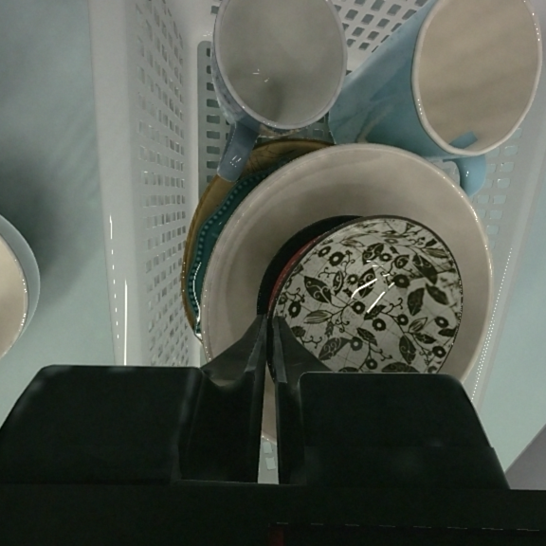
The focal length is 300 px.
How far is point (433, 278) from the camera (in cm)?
17.7
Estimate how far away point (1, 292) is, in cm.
20.7
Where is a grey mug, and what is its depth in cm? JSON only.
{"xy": [266, 79], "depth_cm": 22.2}
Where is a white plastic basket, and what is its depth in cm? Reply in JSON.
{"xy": [114, 139], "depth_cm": 12.5}
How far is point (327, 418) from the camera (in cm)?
3.4
